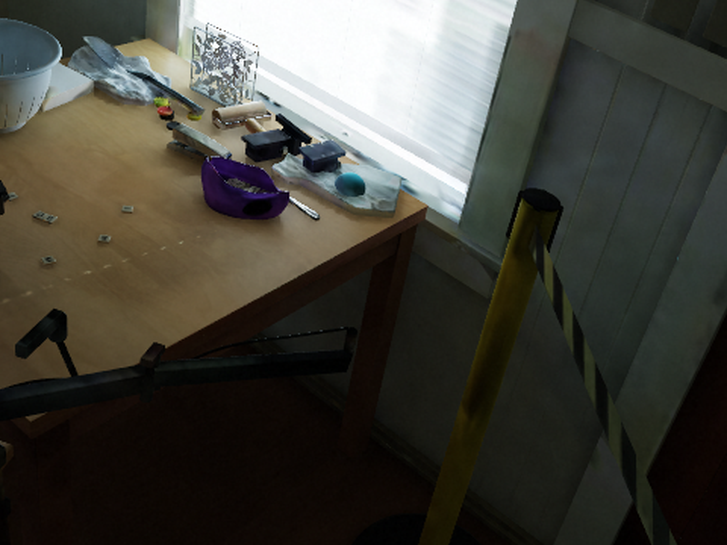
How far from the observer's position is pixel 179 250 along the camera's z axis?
167.2cm

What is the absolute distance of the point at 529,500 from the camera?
2127 mm

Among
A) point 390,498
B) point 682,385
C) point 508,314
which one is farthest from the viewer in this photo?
point 390,498

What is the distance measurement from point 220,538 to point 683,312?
3.687ft

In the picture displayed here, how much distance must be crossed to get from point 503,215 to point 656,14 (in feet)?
1.692

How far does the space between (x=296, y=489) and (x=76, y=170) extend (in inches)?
35.64

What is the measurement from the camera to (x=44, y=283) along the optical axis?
1.552 m

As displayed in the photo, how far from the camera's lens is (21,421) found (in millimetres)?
1345

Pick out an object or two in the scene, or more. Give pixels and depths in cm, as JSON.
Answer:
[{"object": "metal rose napkin holder", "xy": [221, 94], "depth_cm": 209.5}]

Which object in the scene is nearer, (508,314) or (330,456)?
(508,314)

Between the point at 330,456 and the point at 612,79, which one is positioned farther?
the point at 330,456

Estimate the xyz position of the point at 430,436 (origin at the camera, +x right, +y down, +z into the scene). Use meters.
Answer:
(0.168, 0.399, 2.271)

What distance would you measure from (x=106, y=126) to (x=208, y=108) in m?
0.233

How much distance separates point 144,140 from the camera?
1944mm

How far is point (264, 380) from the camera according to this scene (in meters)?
2.495

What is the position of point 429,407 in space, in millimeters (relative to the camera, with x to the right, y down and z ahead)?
(161, 324, 2234)

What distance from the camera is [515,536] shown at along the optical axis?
2.181 m

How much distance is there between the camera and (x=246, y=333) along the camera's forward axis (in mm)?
1657
